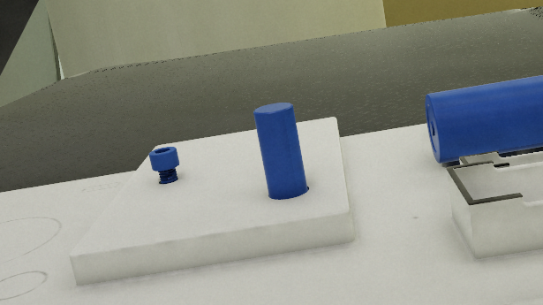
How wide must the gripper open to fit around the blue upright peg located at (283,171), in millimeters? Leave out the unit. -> 16
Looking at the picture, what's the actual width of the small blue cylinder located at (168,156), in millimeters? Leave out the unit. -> 13
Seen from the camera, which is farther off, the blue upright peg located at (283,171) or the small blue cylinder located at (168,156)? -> small blue cylinder
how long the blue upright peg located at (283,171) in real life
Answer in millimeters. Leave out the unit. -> 39
